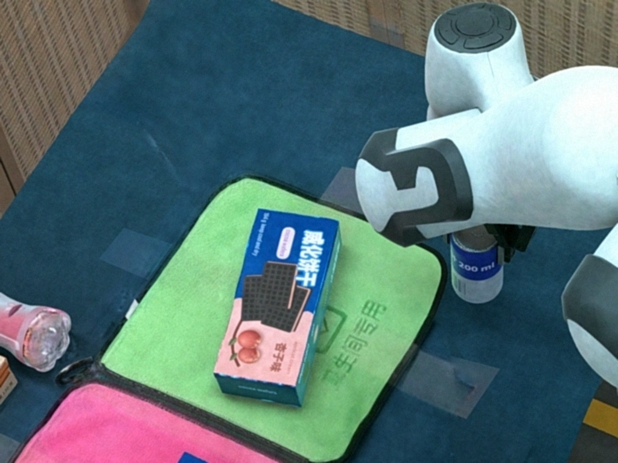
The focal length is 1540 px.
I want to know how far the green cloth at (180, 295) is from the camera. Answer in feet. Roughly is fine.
about 6 feet

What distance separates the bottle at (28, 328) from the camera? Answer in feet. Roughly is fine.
about 5 feet

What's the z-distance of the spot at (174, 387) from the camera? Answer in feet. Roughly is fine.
about 5 feet

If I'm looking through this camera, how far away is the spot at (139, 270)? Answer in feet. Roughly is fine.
about 6 feet

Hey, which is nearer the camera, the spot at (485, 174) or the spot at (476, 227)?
the spot at (485, 174)

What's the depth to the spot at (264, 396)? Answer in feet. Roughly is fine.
about 5 feet

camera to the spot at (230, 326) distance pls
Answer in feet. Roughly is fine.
about 5 feet

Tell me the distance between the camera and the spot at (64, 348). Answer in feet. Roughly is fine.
about 5 feet

